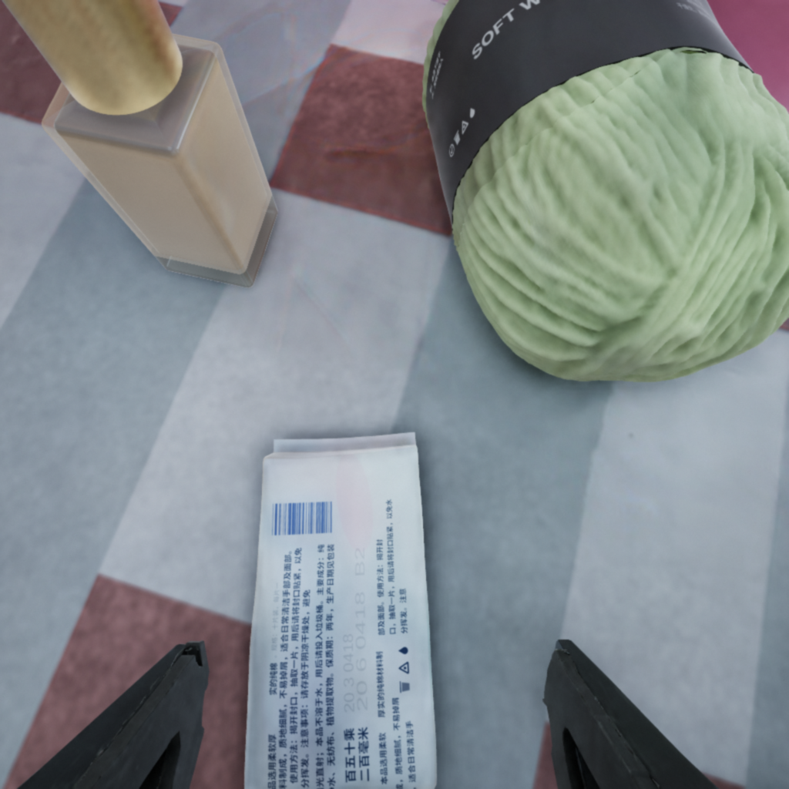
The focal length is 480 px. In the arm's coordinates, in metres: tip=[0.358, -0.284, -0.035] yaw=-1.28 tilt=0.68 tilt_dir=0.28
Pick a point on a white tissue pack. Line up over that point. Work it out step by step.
White tissue pack: pixel (353, 644)
Spot straight below the gripper: (377, 640)
Error right in the picture ≈ -0.006 m
Error up in the picture ≈ -0.001 m
Picture right, in the arm's axes = (cos(yaw), sin(yaw)) = (cos(-1.28), sin(-1.28)) = (0.287, -0.958)
Picture up, in the arm's axes = (-sin(yaw), cos(yaw)) = (0.958, 0.287)
Move = error right · picture right + error up · picture up = -0.006 · (0.287, -0.958) + (-0.001) · (0.958, 0.287) = (-0.003, 0.005) m
New position = tip + move = (0.358, -0.284) + (-0.003, 0.005) = (0.355, -0.279) m
Distance to move = √((-0.003)² + 0.005²) = 0.006 m
Lined up already (within 0.02 m)? 0.006 < 0.02, so yes
